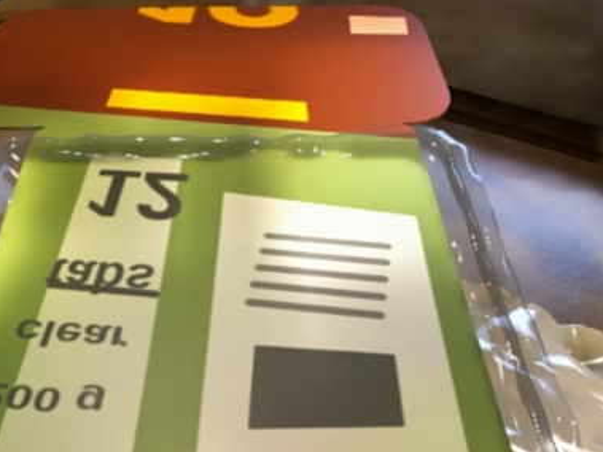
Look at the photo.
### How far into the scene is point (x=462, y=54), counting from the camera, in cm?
33.1 centimetres

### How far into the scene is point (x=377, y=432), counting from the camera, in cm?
6.4 centimetres

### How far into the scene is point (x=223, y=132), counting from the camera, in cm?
9.6 centimetres

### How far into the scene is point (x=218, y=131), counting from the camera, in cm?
9.7 centimetres

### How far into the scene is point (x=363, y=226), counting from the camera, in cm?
8.4 centimetres

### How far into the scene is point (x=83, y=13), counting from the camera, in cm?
11.9 centimetres

